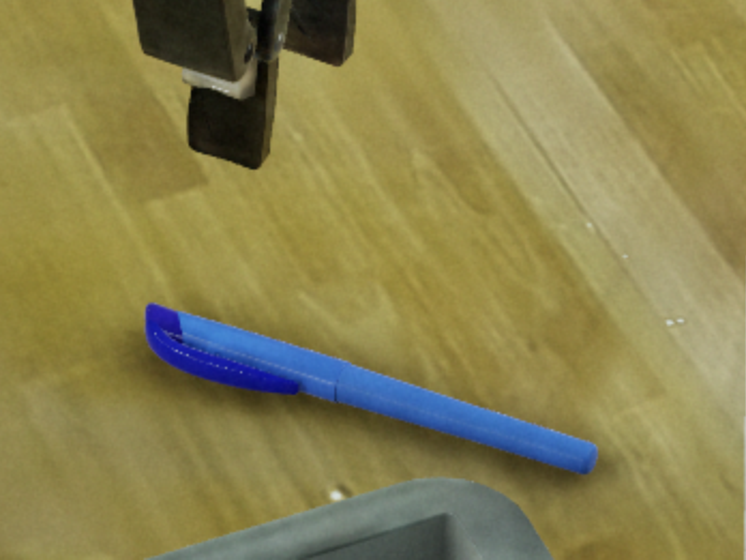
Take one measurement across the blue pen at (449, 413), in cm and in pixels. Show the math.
Real span ~ 7.6 cm
Opposite edges: (339, 381), (598, 458)
Apparent span = sqrt((598 - 339)**2 + (458 - 381)**2) = 270 px
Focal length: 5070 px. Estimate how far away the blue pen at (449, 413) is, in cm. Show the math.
Distance = focal length * real span / apparent span = 5070 * 7.6 / 270 = 142.7 cm
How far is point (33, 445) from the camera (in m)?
1.38
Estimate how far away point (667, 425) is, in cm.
138.1
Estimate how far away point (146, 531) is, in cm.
134.9
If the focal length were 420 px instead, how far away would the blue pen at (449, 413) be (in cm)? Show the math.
Distance = focal length * real span / apparent span = 420 * 7.6 / 270 = 11.8 cm
